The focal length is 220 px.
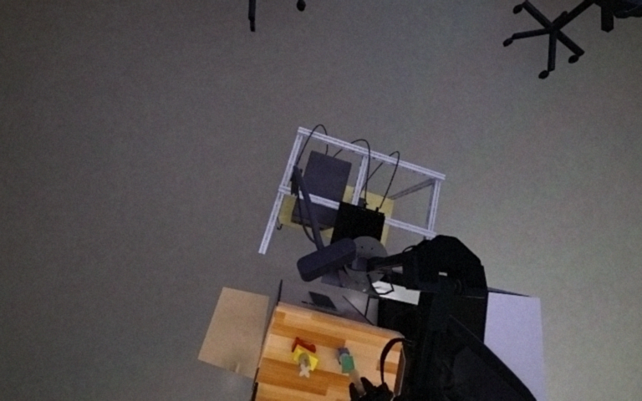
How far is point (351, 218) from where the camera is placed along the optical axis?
2.210 feet

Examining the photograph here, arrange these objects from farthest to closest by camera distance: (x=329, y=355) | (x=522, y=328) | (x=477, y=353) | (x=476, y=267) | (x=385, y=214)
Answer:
1. (x=385, y=214)
2. (x=522, y=328)
3. (x=477, y=353)
4. (x=329, y=355)
5. (x=476, y=267)

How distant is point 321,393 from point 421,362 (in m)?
0.48

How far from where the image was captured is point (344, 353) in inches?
24.13

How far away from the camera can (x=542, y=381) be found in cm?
76.4

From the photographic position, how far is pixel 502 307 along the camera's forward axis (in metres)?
0.79

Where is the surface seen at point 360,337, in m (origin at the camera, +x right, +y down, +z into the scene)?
(0.118, 0.407, 0.658)

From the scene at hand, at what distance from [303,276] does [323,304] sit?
58.9 cm

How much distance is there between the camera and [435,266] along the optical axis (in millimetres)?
280

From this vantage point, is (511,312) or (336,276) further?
(511,312)

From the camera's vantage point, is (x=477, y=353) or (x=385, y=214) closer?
(x=477, y=353)

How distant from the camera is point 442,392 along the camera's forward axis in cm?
67.2

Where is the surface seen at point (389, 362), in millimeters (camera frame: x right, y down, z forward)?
(201, 481, 657)

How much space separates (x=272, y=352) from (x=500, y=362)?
2.456 ft

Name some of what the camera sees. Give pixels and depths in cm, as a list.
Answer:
- box [501, 332]: 77.5 cm

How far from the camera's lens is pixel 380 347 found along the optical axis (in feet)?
2.17

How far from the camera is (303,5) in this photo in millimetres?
1445

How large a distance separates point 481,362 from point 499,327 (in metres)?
0.17
